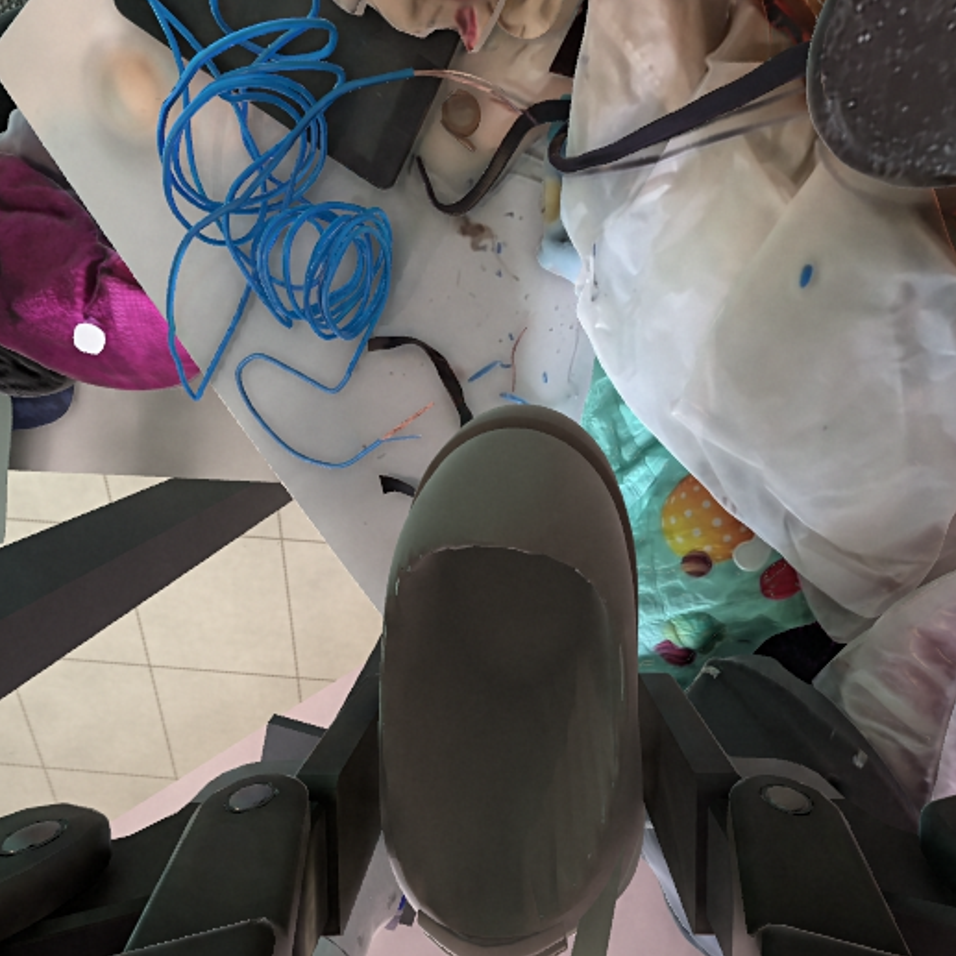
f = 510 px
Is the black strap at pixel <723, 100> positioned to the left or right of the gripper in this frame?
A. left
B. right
B
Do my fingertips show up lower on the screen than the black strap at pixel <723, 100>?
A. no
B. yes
B
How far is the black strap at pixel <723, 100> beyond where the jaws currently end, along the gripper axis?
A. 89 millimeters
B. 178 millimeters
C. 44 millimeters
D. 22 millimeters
A
